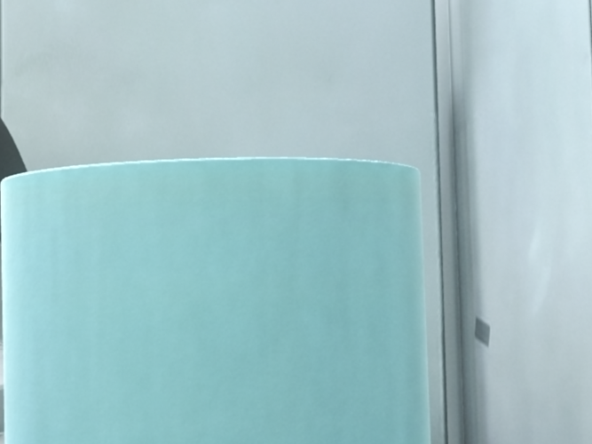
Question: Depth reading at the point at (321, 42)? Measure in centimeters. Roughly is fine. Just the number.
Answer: 86

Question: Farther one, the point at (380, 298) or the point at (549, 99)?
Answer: point at (549, 99)

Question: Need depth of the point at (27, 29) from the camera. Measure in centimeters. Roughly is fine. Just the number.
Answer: 80

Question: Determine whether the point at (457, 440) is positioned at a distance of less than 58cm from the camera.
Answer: no

